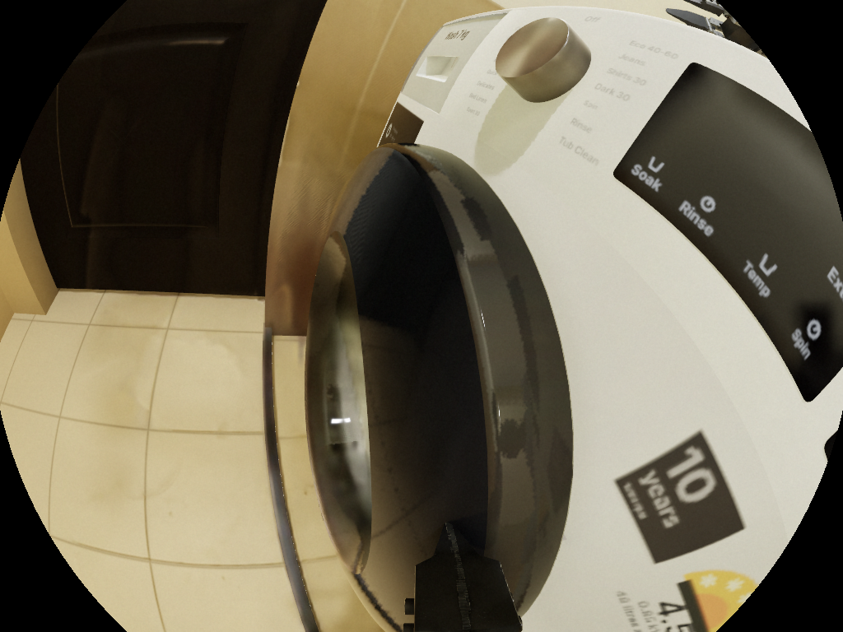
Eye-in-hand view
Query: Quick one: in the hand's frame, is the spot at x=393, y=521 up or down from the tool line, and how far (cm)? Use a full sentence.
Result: For the arm to point straight at the spot at x=393, y=521, its up/down shift in the tool frame is 1.7 centimeters down.
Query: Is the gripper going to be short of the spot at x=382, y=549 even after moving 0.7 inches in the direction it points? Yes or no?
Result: yes
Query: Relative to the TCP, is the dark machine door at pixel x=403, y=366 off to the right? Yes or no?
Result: no
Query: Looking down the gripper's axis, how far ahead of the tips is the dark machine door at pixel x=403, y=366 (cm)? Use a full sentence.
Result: In the pointing direction, the distance still to close between the jaws and the dark machine door at pixel x=403, y=366 is 2.0 centimeters.
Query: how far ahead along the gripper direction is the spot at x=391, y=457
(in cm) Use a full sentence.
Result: In the gripper's forward direction, the gap from the tips to the spot at x=391, y=457 measures 2.6 centimeters.
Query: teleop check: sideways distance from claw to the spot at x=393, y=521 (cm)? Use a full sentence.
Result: The arm's lateral step to align the jaws with the spot at x=393, y=521 is 2.4 centimeters left.
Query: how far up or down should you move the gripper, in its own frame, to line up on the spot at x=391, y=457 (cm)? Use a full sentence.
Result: For the arm to point straight at the spot at x=391, y=457, its up/down shift in the gripper's frame is 2.0 centimeters up.
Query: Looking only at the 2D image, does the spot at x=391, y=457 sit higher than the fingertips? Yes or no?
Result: Yes.
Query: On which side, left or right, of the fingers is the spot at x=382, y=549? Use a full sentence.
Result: To grasp the spot at x=382, y=549, the jaws have to slide left.
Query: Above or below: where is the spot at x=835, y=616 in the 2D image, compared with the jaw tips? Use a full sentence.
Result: In the 2D image, the spot at x=835, y=616 is below the jaw tips.
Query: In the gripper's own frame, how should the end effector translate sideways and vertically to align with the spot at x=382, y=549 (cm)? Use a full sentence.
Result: In gripper coordinates, pointing the fingers straight at the spot at x=382, y=549 calls for a shift of 3.3 centimeters left and 4.8 centimeters down.
